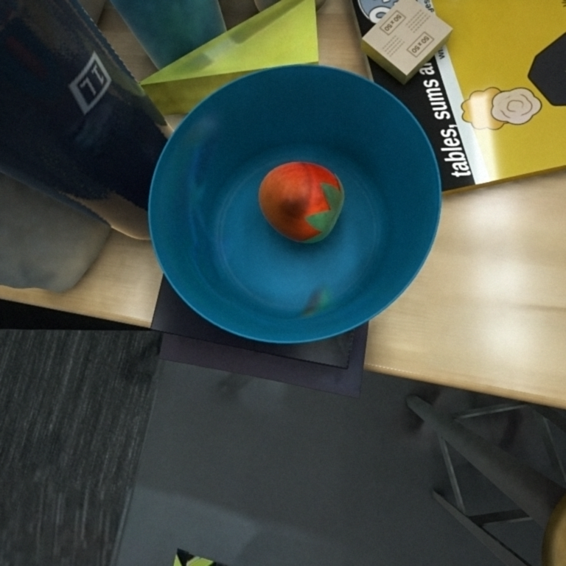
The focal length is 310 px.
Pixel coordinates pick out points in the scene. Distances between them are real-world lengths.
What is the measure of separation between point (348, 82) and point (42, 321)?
910mm

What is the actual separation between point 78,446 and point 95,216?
1.519m

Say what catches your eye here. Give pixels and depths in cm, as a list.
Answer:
- small tan block [399,32]: 24.8 cm

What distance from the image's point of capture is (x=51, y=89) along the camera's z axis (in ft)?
0.414

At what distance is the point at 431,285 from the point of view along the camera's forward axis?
0.772 ft

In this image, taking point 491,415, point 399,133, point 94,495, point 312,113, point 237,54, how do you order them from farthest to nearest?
point 94,495 → point 491,415 → point 237,54 → point 312,113 → point 399,133

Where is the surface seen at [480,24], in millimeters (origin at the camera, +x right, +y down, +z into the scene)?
(161, -210, 253)

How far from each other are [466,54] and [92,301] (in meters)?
0.372

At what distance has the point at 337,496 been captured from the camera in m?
1.139

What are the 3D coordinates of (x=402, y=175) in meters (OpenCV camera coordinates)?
(0.057, -0.051, 0.147)

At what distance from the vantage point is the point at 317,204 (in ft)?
0.458

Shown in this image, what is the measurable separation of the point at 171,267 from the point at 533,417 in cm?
140.6

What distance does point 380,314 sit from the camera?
0.237 meters

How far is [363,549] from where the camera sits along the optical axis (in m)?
1.100

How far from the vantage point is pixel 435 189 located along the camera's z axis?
12.5 centimetres

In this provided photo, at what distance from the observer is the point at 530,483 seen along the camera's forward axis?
584 mm

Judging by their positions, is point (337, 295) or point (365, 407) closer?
point (337, 295)

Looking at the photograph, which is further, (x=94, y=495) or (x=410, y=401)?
(x=94, y=495)
